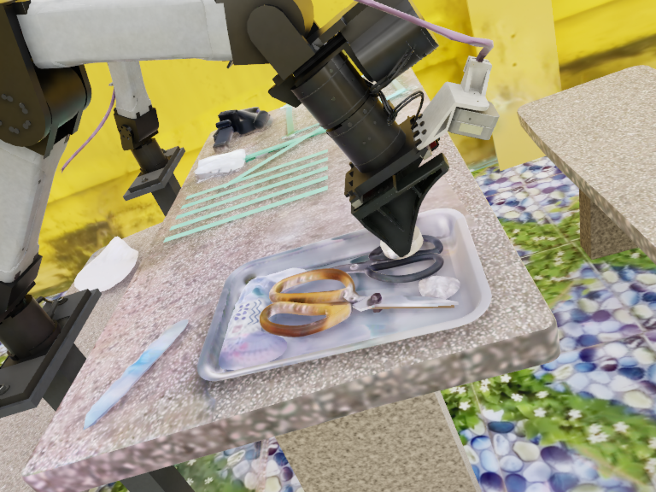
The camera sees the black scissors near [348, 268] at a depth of 23.6 inches.
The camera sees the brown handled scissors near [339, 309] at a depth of 20.9 inches.
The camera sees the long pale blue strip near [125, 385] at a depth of 22.1 inches.
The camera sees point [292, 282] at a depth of 23.6 inches.
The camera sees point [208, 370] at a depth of 20.5 inches.
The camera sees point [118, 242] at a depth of 58.3 inches.
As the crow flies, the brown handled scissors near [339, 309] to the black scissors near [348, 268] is 3.2 inches.
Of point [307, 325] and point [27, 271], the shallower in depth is point [307, 325].
